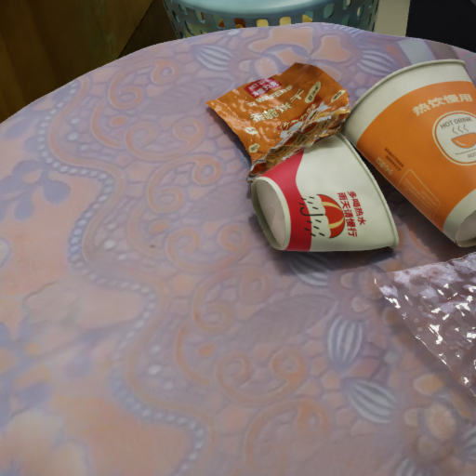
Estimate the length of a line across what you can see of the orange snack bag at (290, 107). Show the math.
True span ≈ 8.3 cm
Edges: (238, 136), (338, 83)
Span in the image = √((338 − 238)² + (136 − 83)²) = 113 px
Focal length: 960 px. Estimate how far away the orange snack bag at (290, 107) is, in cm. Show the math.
Distance = focal length × true span / span in the image = 960 × 8.3 / 113 = 70.5 cm
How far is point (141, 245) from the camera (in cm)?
67.6
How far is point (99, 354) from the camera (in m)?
0.632
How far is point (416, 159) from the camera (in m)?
0.650
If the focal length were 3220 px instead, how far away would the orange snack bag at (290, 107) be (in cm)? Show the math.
Distance = focal length × true span / span in the image = 3220 × 8.3 / 113 = 236.5 cm
